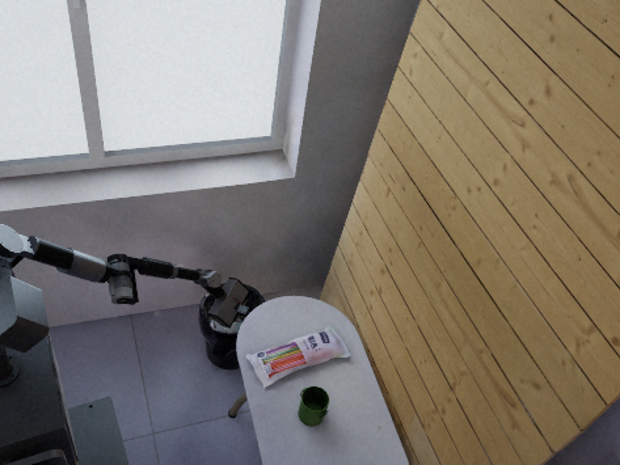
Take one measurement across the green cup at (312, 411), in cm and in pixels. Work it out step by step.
True size ≈ 11.2 cm
Edge pixels: (310, 426), (316, 386)
Size in the image = √((316 − 310)² + (426 − 386)²) = 40 px
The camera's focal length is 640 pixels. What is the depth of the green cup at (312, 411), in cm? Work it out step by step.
Depth = focal length × true size ÷ size in the image = 640 × 11.2 ÷ 40 = 179.2 cm
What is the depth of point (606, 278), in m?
1.101
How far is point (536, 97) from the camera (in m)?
1.200
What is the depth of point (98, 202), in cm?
205.0
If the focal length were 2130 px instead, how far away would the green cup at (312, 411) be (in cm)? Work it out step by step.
Depth = focal length × true size ÷ size in the image = 2130 × 11.2 ÷ 40 = 596.4 cm
